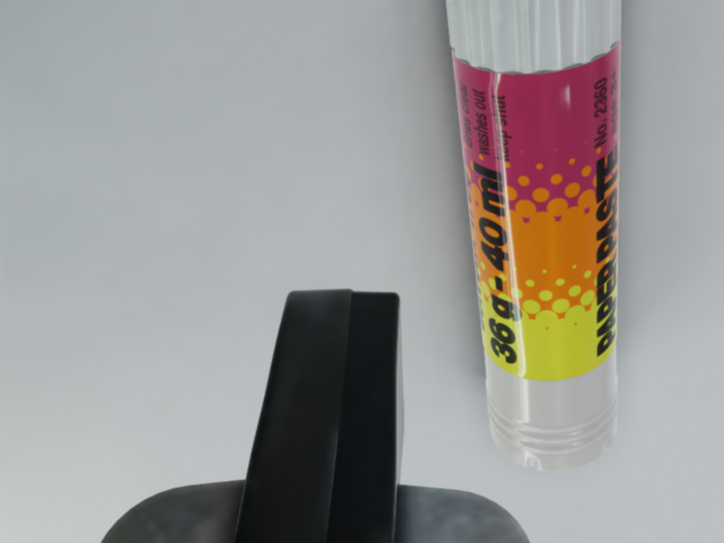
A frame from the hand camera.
Where is point (699, 114) left-right relative to the gripper fingers, and how far in centimetres? Count right as positive. 6.4
Is point (57, 173) rightward of where the gripper currently is? no
how much further does the gripper need to advance to be level with point (594, 534)
I need it in centimetres. 9.2
How much reach is still needed along the approach axis to get level with point (699, 114) in centimetres? 8.9
Q: lateral offset of point (594, 534) from the end effector's fingertips. I need it in centimetres. Count right as positive. 5.8
